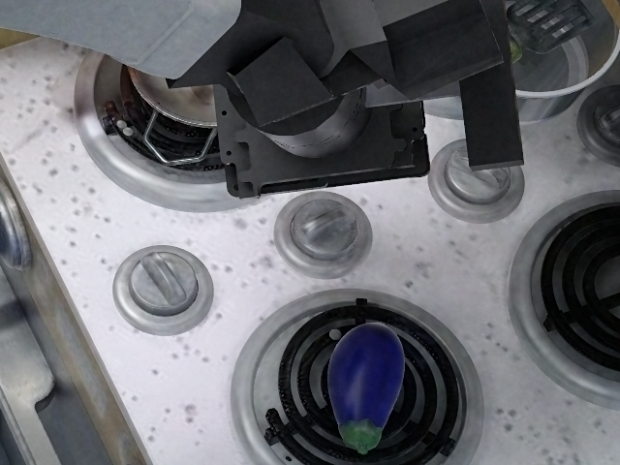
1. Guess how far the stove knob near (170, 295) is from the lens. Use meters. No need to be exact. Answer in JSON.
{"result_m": 1.4}
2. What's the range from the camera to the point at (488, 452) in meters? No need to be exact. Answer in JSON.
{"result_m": 1.4}
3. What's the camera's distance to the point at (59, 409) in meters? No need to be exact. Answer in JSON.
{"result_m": 1.6}
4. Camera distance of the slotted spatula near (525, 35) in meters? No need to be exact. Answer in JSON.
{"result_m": 1.5}
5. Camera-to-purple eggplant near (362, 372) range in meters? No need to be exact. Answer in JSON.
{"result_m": 1.4}
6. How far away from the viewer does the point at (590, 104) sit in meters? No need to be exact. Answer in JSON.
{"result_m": 1.6}
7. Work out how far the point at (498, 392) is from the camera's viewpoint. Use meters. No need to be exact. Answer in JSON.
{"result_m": 1.5}
